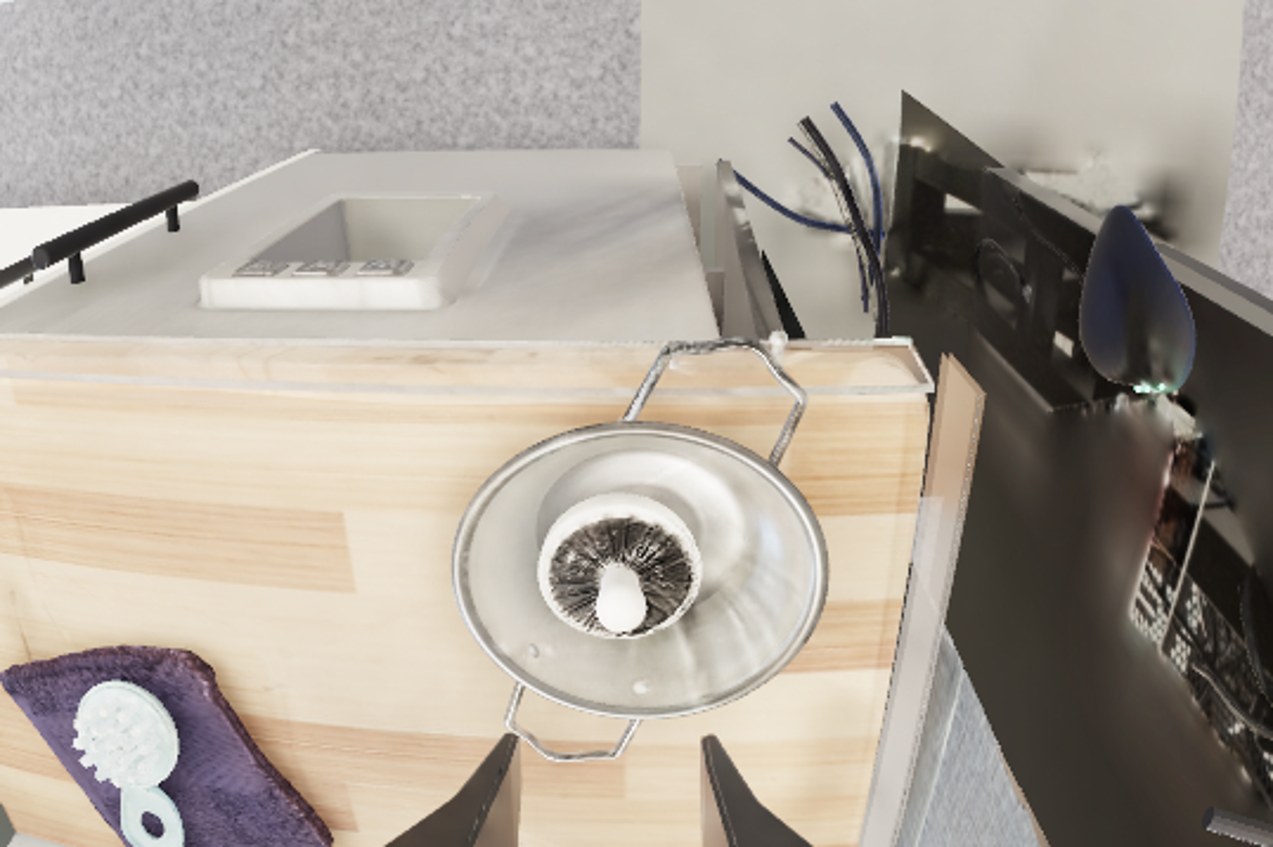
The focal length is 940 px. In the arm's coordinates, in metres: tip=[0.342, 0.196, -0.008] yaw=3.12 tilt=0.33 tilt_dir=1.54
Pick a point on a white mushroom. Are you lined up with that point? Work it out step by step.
White mushroom: pixel (599, 559)
Where the gripper would land: (620, 529)
Gap right in the picture ≈ -0.006 m
Gap up in the picture ≈ -0.009 m
Picture right, in the arm's axes = (cos(yaw), sin(yaw)) = (cos(3.12), sin(3.12)) = (-1.000, 0.022)
Picture up, in the arm's axes = (-sin(yaw), cos(yaw)) = (-0.022, -1.000)
Move = gap right × picture right + gap up × picture up = -0.006 × (-1.000, 0.022) + (-0.009) × (-0.022, -1.000) = (0.006, 0.009) m
Goal = tip + move = (0.342, 0.196) + (0.006, 0.009) = (0.348, 0.205) m
Distance to move = √(0.006² + 0.009²) = 0.011 m
Lined up (within 0.02 m)? 0.011 < 0.02, so yes
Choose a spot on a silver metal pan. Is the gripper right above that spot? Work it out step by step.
Silver metal pan: pixel (500, 580)
Where the gripper would land: (620, 529)
Gap right in the picture ≈ -0.035 m
Gap up in the picture ≈ -0.024 m
Picture right, in the arm's axes = (cos(yaw), sin(yaw)) = (cos(3.12), sin(3.12)) = (-1.000, 0.022)
Picture up, in the arm's axes = (-sin(yaw), cos(yaw)) = (-0.022, -1.000)
Move = gap right × picture right + gap up × picture up = -0.035 × (-1.000, 0.022) + (-0.024) × (-0.022, -1.000) = (0.036, 0.023) m
Goal = tip + move = (0.342, 0.196) + (0.036, 0.023) = (0.378, 0.219) m
Distance to move = √(0.036² + 0.023²) = 0.043 m
Lined up (within 0.02 m)? 0.043 ≥ 0.02, so no
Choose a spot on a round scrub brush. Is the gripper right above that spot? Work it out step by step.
Round scrub brush: pixel (124, 739)
Where the gripper would land: (620, 529)
Gap right in the picture ≈ -0.178 m
Gap up in the picture ≈ -0.099 m
Picture right, in the arm's axes = (cos(yaw), sin(yaw)) = (cos(3.12), sin(3.12)) = (-1.000, 0.022)
Picture up, in the arm's axes = (-sin(yaw), cos(yaw)) = (-0.022, -1.000)
Move = gap right × picture right + gap up × picture up = -0.178 × (-1.000, 0.022) + (-0.099) × (-0.022, -1.000) = (0.180, 0.095) m
Goal = tip + move = (0.342, 0.196) + (0.180, 0.095) = (0.522, 0.291) m
Distance to move = √(0.180² + 0.095²) = 0.204 m
Lined up (within 0.02 m)? 0.204 ≥ 0.02, so no
